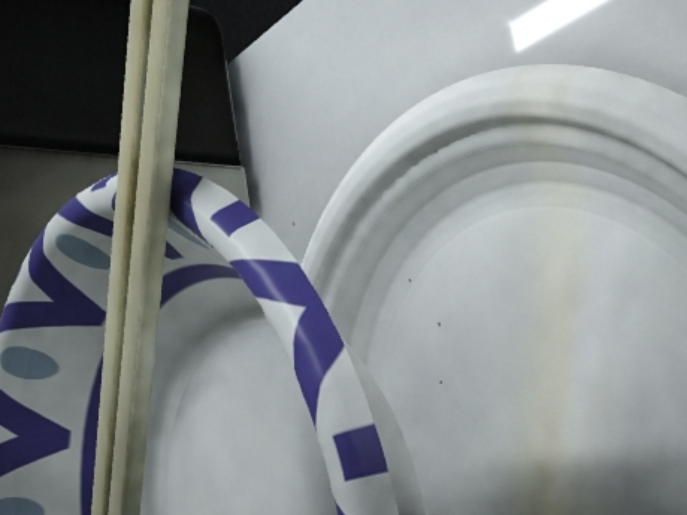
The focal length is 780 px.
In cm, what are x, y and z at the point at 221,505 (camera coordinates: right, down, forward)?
(-3.0, 6.1, 19.6)

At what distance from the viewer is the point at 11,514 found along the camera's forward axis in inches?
8.17

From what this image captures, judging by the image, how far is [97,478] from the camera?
15.0cm

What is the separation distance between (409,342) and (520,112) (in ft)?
0.330

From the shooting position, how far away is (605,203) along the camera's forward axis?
21.6cm

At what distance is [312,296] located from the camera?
0.391 feet

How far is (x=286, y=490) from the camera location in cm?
17.8

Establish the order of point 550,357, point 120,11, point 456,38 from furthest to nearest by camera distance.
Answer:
point 120,11 > point 456,38 > point 550,357

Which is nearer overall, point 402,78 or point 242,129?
point 402,78

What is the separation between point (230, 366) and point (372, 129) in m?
0.137

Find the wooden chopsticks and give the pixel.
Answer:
(142,339)

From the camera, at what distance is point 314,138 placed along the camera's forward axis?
0.332m

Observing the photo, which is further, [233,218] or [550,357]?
[550,357]

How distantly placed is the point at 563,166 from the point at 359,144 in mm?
105

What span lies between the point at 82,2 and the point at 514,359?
0.232 m

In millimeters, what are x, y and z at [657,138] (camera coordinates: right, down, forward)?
(75, -28, 180)

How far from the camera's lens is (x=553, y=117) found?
0.678 ft

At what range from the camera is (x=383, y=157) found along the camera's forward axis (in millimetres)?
260
